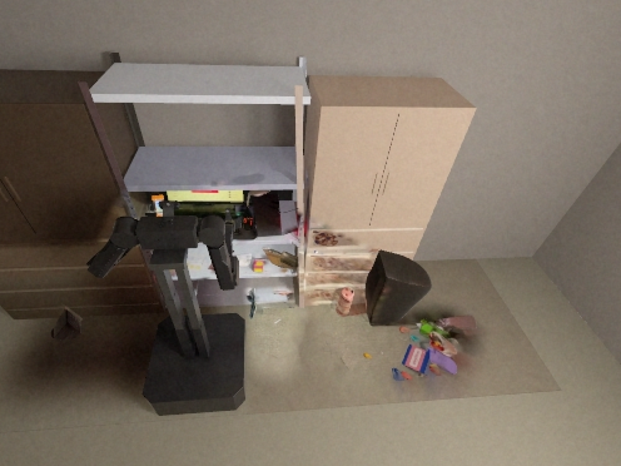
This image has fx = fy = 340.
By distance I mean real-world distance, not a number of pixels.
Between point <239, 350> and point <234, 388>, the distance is 0.26 m.
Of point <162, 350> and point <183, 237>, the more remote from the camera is point <162, 350>.
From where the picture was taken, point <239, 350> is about 2.20 m away.
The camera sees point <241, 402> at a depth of 2.12 m.
